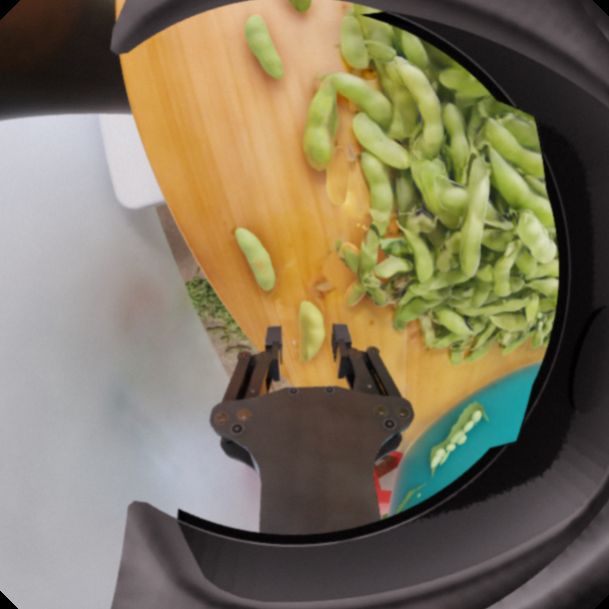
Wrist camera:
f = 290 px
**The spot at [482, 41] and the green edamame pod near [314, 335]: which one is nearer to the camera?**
spot at [482, 41]

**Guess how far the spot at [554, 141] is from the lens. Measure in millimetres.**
10

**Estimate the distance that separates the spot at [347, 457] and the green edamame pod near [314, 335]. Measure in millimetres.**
105

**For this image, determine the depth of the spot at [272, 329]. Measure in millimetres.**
171

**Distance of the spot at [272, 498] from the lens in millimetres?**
86

